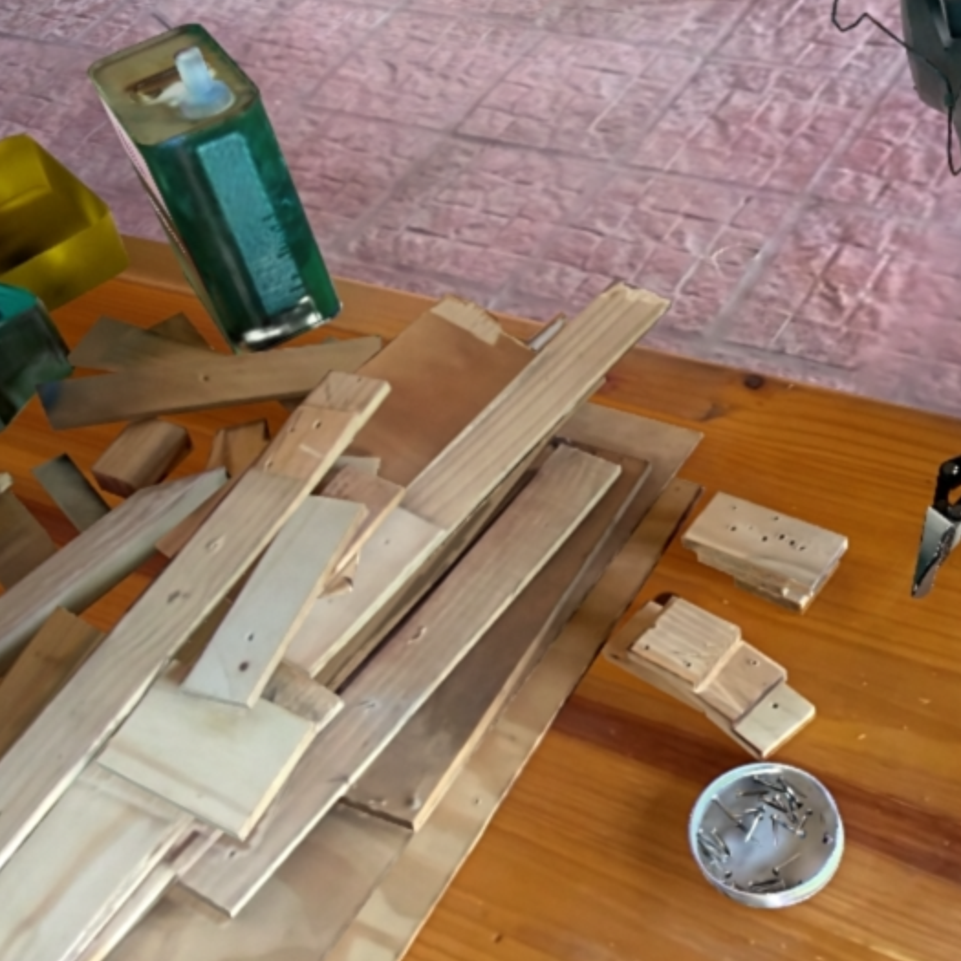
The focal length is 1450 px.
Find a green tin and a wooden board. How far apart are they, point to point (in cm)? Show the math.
Green tin: pixel (187, 158), depth ~ 112.5 cm
Wooden board: pixel (315, 639), depth ~ 95.5 cm
Gap in the image plane ~ 38.0 cm
Depth gap = 112.5 - 95.5 = 17.0 cm
Distance = sqrt(gap in the image plane**2 + depth gap**2) = sqrt(38.0**2 + 17.0**2) = 41.6 cm
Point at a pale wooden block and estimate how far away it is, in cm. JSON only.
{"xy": [731, 520], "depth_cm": 100.1}
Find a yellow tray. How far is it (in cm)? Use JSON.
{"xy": [8, 238], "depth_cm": 149.1}
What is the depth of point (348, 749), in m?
0.93
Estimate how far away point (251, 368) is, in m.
1.22
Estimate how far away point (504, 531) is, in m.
1.04
